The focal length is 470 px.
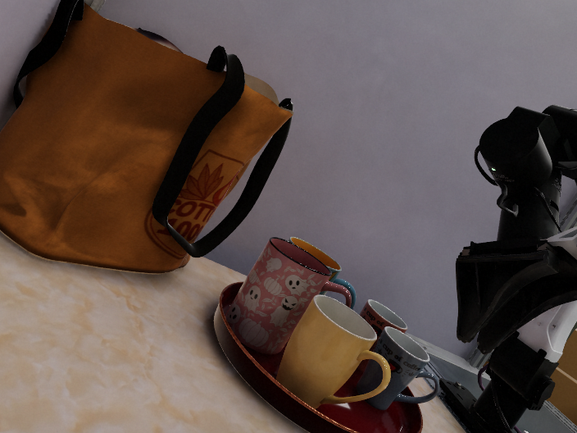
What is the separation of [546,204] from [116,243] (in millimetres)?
456

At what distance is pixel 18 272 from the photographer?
1.528 feet

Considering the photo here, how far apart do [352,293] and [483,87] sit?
20.78 inches

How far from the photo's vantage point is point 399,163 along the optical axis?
91.4 cm

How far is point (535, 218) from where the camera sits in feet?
1.50

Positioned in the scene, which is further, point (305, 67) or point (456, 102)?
point (456, 102)

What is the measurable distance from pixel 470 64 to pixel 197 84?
0.59 metres

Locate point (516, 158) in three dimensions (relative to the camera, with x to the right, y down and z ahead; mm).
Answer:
(213, -54, 427)

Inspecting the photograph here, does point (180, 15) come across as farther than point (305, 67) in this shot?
No

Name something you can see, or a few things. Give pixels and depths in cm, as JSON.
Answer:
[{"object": "yellow cup", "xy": [306, 360], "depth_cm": 49.2}, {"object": "blue-grey cup", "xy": [391, 345], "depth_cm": 59.0}]

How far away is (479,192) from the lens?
0.99 m

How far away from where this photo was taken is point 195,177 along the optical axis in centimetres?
57.0

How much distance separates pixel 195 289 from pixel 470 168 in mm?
626

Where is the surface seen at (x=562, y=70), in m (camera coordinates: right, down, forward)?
(0.573, -0.304, 0.945)

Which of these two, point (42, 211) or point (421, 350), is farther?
point (421, 350)

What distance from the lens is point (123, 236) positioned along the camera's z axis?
0.56 meters

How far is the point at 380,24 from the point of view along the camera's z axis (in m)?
0.81

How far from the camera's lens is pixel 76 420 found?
0.34 meters
